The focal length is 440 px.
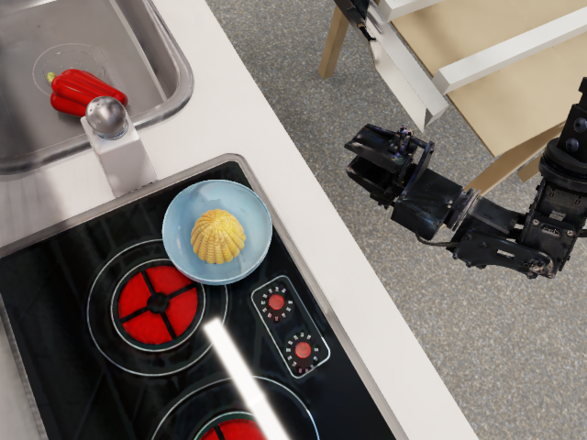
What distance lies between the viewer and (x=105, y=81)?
0.458 m

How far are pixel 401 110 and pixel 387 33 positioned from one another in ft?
2.315

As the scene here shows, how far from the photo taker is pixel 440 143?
1.090 metres

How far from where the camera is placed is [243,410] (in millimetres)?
301

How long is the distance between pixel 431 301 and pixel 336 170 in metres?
0.359

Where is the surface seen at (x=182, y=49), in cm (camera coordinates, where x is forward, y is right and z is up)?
(40.8, -10.4, 15.8)

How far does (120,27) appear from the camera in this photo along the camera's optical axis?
48.5cm

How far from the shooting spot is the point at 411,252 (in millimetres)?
974

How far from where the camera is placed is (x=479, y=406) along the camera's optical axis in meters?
0.873

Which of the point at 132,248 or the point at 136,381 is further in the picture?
the point at 132,248

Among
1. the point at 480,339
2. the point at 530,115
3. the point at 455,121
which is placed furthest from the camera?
the point at 455,121

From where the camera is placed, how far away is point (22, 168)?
0.343 meters

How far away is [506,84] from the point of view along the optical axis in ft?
1.484

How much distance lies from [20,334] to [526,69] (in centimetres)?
52.1

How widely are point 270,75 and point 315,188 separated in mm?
802

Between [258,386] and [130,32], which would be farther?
[130,32]

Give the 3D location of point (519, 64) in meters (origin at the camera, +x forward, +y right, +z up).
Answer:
(0.465, 0.240, 0.165)
